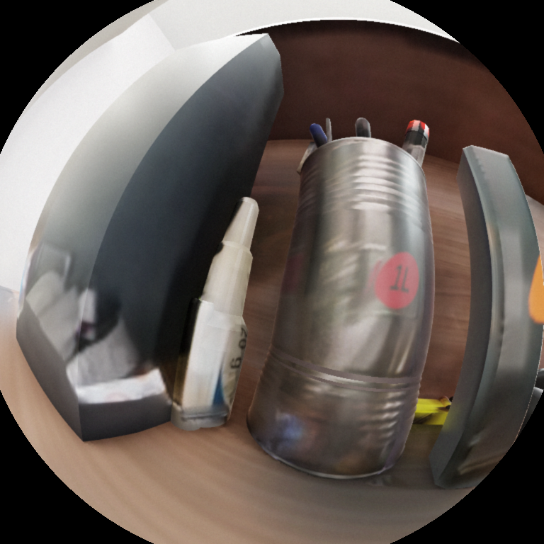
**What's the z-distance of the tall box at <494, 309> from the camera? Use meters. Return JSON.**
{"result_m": 0.041}

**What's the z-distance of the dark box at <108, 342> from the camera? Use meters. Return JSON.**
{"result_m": 0.042}

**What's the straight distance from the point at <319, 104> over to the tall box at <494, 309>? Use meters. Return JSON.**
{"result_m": 0.275}

